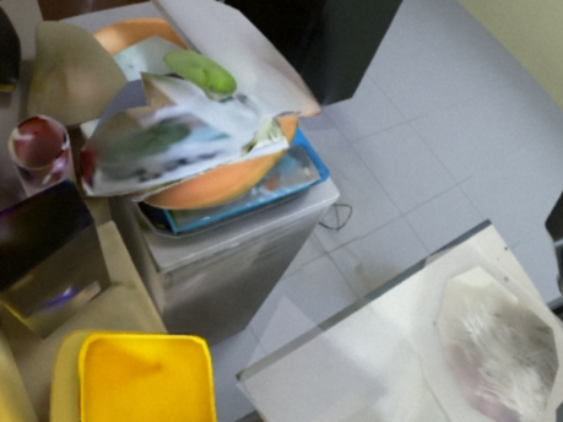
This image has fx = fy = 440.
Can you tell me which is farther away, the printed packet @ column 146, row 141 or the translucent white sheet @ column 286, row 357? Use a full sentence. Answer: Comparing how far the printed packet @ column 146, row 141 and the translucent white sheet @ column 286, row 357 are from the camera, the farther is the translucent white sheet.
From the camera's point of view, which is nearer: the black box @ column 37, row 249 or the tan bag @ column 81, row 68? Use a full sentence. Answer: The nearer to the camera, of the black box @ column 37, row 249 and the tan bag @ column 81, row 68, is the black box.
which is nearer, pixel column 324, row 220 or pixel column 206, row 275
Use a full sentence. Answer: Pixel column 324, row 220 and pixel column 206, row 275 differ in depth, and the closer of them is pixel column 206, row 275.
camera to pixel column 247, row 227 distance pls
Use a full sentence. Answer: Pixel column 247, row 227 sits 0.631 metres from the camera.
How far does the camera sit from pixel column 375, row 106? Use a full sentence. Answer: The estimated depth of pixel column 375, row 106 from the camera is 2.154 metres.
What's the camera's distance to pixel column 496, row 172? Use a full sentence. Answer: The camera's distance to pixel column 496, row 172 comes out to 2.156 metres.
